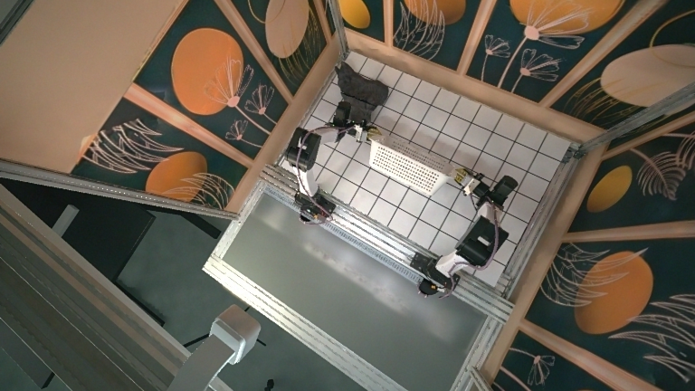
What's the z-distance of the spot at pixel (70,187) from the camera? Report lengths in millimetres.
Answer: 650
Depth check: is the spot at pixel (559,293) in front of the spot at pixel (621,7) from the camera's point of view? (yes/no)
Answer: no
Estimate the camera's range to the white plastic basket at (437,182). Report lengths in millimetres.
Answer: 1010
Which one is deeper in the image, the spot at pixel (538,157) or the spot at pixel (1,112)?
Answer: spot at pixel (538,157)
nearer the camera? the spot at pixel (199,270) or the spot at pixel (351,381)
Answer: spot at pixel (351,381)
